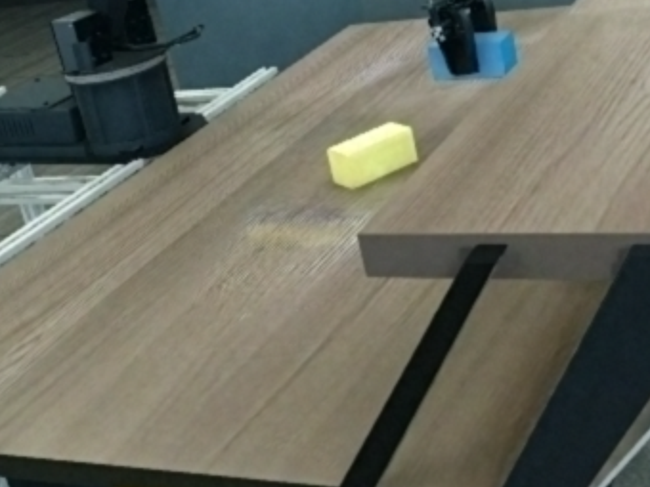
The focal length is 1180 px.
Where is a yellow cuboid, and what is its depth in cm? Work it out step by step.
Position in the image: (396, 151)
Edges: (333, 172), (412, 138)
Size in the image = √((412 − 333)² + (172 − 138)²) = 86 px
Actual size ≈ 6.6 cm
Distance = focal length × actual size / size in the image = 1180 × 6.6 / 86 = 90.6 cm
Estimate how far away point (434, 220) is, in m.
0.475
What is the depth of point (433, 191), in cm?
50.4
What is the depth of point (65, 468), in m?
0.603
